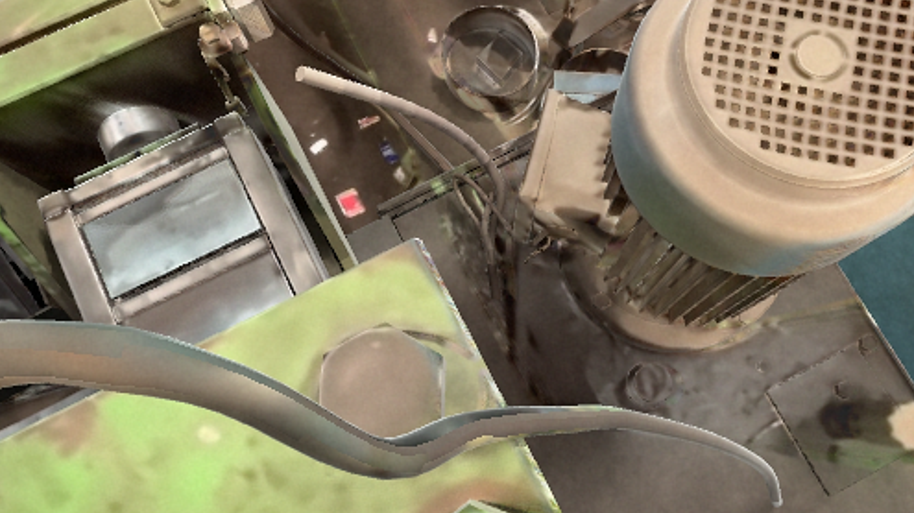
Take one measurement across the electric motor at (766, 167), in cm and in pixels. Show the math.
Actual size ~ 19.4 cm
Endpoints: (642, 22), (843, 257)
Size in pixels = sqrt((843 - 642)**2 + (257 - 22)**2) = 309 px
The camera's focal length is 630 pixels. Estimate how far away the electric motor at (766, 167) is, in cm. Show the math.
Distance from the camera = focal length * actual size / size in pixels = 630 * 19.4 / 309 = 39.6 cm
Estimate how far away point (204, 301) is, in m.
0.44
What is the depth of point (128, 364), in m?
0.09
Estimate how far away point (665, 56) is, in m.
0.39
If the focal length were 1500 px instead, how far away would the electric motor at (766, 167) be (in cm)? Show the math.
Distance from the camera = focal length * actual size / size in pixels = 1500 * 19.4 / 309 = 94.2 cm
